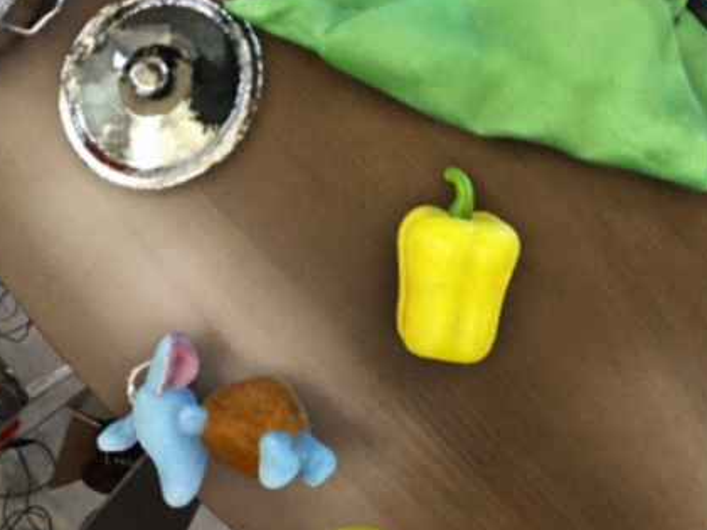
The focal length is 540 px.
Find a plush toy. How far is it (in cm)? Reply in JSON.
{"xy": [164, 411], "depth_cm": 20.1}
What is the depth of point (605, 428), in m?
0.23
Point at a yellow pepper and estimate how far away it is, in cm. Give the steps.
Location: (440, 308)
Edge pixels: (426, 356), (472, 192)
Size in pixels = √((472 − 426)² + (356 − 192)²) = 170 px
Actual size ≈ 6.5 cm
Distance = focal length × actual size ÷ size in pixels = 540 × 6.5 ÷ 170 = 20.6 cm
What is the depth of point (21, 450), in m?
0.95
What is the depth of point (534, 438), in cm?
23.1
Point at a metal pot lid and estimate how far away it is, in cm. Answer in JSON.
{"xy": [128, 121], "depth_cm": 22.7}
